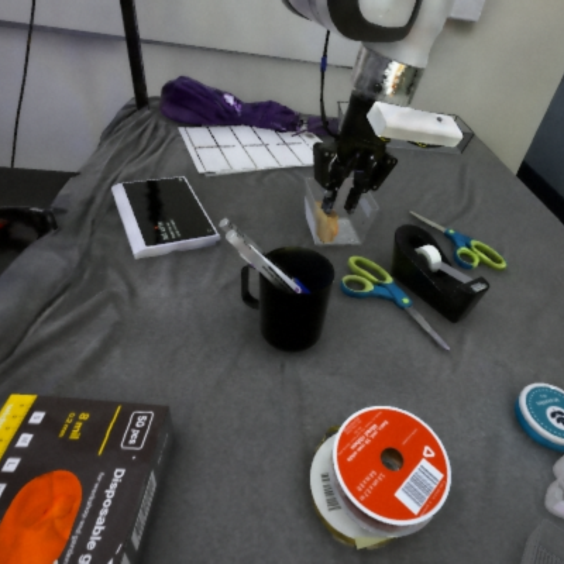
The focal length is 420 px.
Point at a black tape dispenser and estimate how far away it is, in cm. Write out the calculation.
Pixel: (413, 257)
Edge pixels: (393, 240), (474, 305)
Span in the image = sqrt((474 - 393)^2 + (305 - 240)^2) = 104 px
True span: about 14.6 cm
Distance = focal length * true span / span in the image = 420 * 14.6 / 104 = 59.0 cm
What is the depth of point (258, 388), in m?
0.457
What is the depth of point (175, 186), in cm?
71.1
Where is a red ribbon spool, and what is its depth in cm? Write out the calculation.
Pixel: (416, 458)
Edge pixels: (345, 513), (429, 428)
Span in the image = sqrt((429 - 345)^2 + (513 - 428)^2) = 120 px
True span: about 10.2 cm
Distance = focal length * true span / span in the image = 420 * 10.2 / 120 = 35.7 cm
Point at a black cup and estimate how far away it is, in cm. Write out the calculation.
Pixel: (289, 316)
Edge pixels: (287, 247), (287, 352)
Span in the image = 352 - 247 = 105 px
True span: about 12.3 cm
Distance = focal length * true span / span in the image = 420 * 12.3 / 105 = 49.2 cm
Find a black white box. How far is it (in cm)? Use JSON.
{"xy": [182, 220], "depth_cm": 64.1}
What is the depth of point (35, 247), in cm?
54.5
